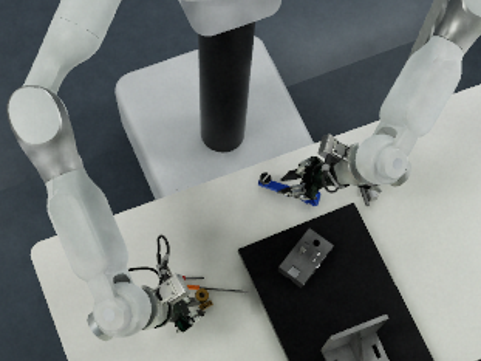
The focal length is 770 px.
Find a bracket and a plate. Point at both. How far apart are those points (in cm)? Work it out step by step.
Bracket: at (351, 355), depth ≈ 159.2 cm
Plate: at (358, 278), depth ≈ 165.8 cm
Offset in the image plane ≈ 15.9 cm
Depth offset = 165.8 - 159.2 = 6.6 cm
Distance = √(offset in the image plane² + depth offset²) = √(15.9² + 6.6²) = 17.2 cm
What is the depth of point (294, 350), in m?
1.60
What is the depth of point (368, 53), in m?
2.69
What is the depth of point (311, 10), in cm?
272.1
